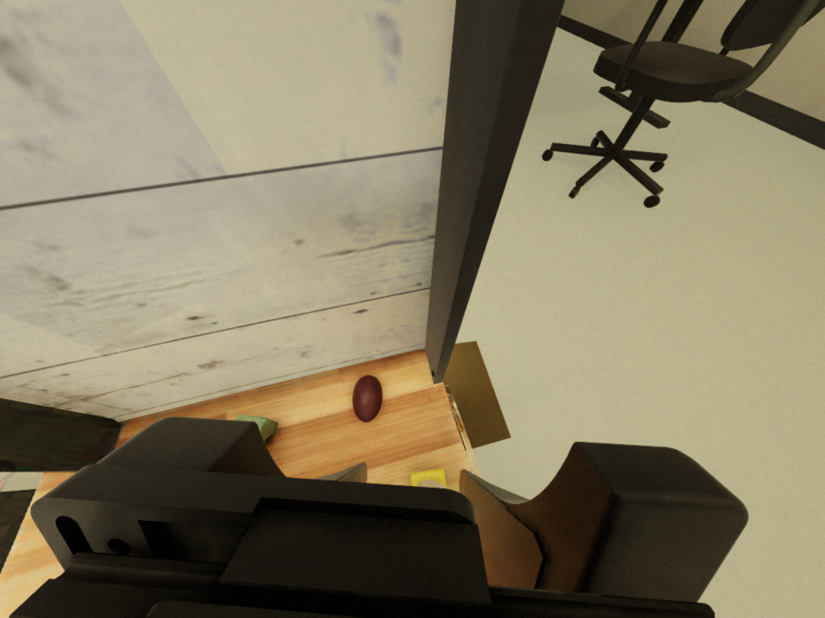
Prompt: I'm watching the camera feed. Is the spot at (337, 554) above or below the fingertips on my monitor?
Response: below

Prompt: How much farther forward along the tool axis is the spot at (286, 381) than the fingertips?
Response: 137 millimetres

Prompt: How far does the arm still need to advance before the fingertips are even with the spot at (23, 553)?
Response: 18 millimetres

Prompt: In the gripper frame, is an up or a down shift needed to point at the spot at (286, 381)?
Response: down

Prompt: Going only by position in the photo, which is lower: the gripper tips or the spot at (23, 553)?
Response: the spot at (23, 553)

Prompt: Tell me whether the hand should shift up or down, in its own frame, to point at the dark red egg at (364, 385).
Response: down

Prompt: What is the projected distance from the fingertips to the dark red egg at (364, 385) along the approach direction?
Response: 124 millimetres

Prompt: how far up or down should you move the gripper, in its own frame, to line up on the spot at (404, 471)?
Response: down 93 millimetres

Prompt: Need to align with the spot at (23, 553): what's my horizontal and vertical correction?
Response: left 325 millimetres, then down 130 millimetres

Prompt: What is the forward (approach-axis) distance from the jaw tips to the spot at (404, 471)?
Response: 77 millimetres

